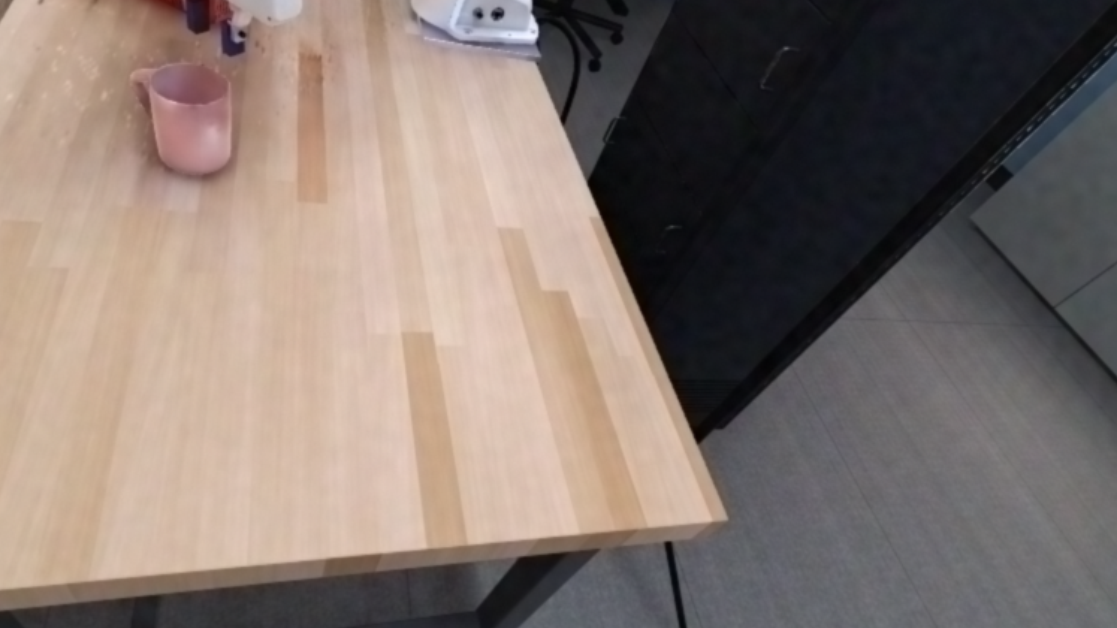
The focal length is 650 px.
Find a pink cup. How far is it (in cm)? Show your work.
Location: (183, 118)
Endpoints: (180, 62), (180, 171)
Span in the image = 171 - 62 = 109 px
Actual span ≈ 11.7 cm
Distance from the camera = focal length * actual span / span in the image = 650 * 11.7 / 109 = 69.8 cm
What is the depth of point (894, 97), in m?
0.882
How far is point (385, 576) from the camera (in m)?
1.243
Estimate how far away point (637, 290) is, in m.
1.200
